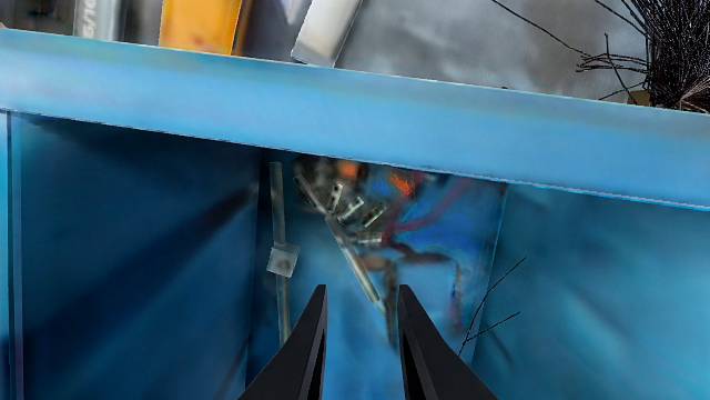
the spot at pixel [569, 197] offset from gripper (L/R) (inches; use signs: + is right):
3
L/R of the spot at pixel [220, 233] w.r.t. gripper:
left
the spot at pixel [330, 353] lateral side relative to the gripper:
left
